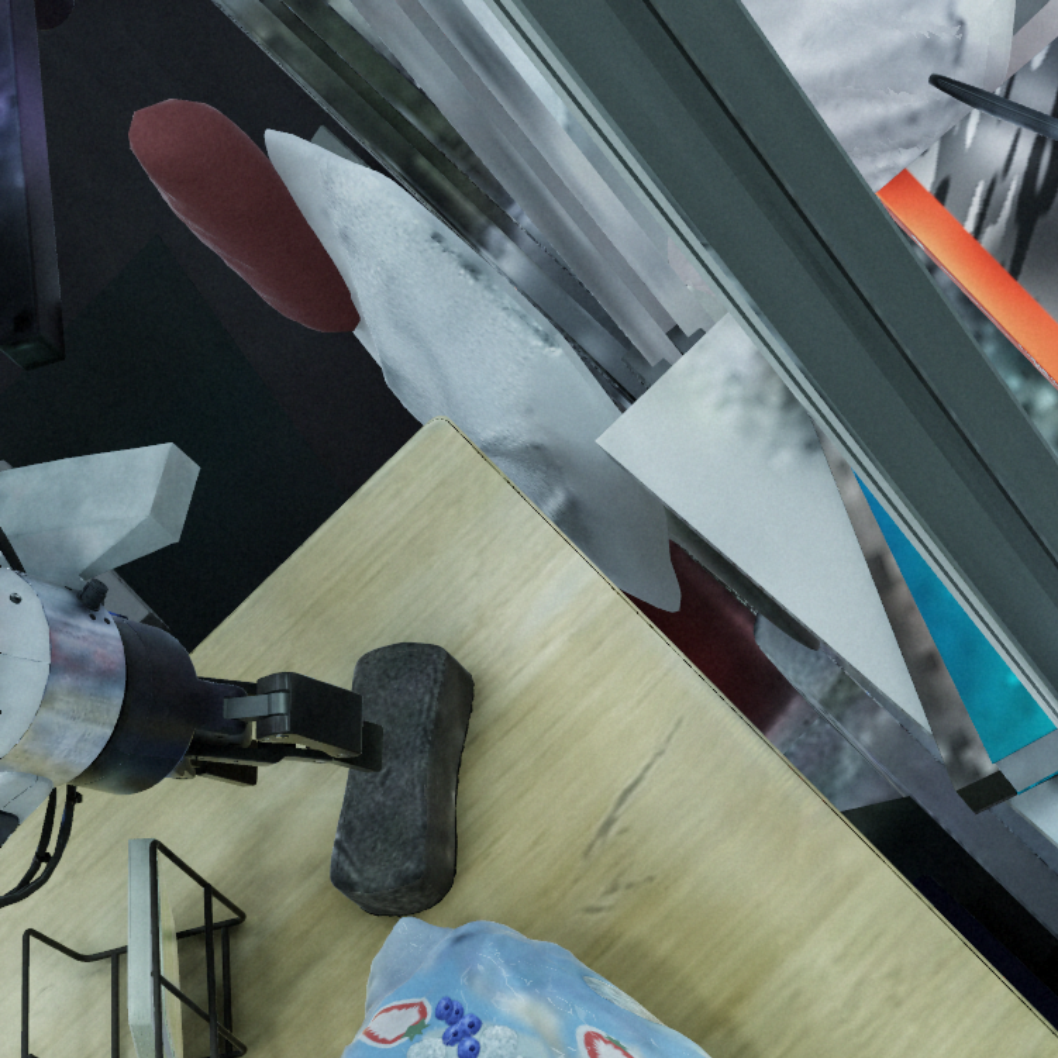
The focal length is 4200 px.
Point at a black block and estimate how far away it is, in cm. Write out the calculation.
Position in the image: (386, 845)
Endpoints: (388, 915), (416, 642)
Apparent span = √((416 − 388)² + (915 − 642)²) = 274 px
Real span ≈ 13.1 cm
Distance = focal length × real span ÷ apparent span = 4200 × 13.1 ÷ 274 = 200.8 cm
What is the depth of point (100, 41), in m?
3.31
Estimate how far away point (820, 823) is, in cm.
190.1
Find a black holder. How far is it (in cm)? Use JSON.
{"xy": [227, 968], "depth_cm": 198.1}
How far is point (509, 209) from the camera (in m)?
2.39
